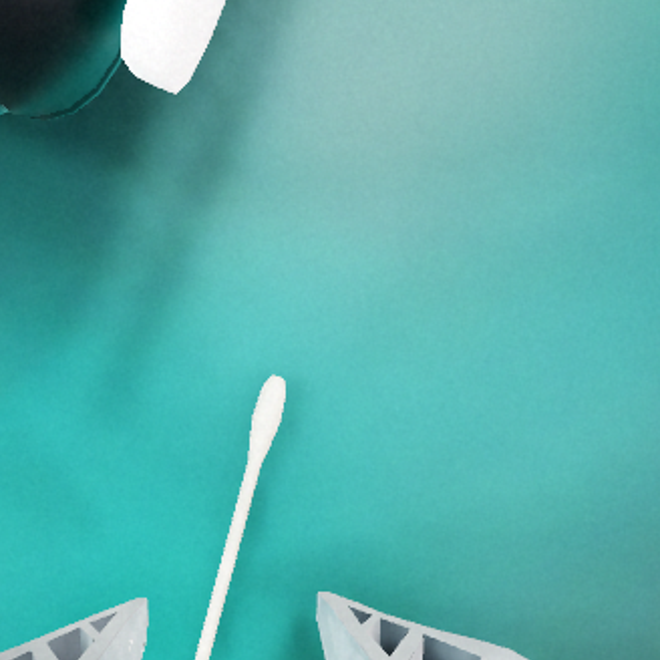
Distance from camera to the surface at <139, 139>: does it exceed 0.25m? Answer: No.
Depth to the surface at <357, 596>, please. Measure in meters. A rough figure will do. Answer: About 0.13m.
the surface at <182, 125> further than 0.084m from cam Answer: Yes.
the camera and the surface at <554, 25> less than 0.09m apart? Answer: No.
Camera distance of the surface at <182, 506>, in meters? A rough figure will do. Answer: About 0.13m.
